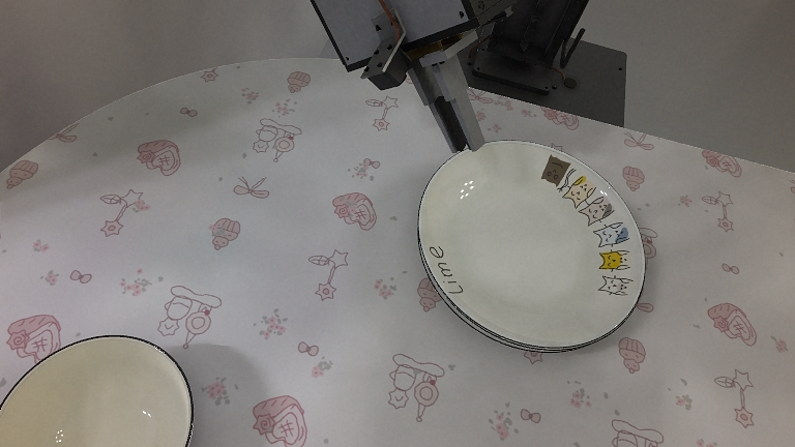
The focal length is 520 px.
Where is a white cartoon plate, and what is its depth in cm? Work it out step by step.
Pixel: (514, 255)
Edge pixels: (447, 160), (615, 328)
Size in pixels = √((615 - 447)² + (328 - 160)²) = 238 px
Actual size ≈ 20.3 cm
Depth = focal length · actual size / size in pixels = 520 · 20.3 / 238 = 44.4 cm
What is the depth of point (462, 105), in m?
0.394
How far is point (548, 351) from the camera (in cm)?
41.7
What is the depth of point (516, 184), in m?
0.504
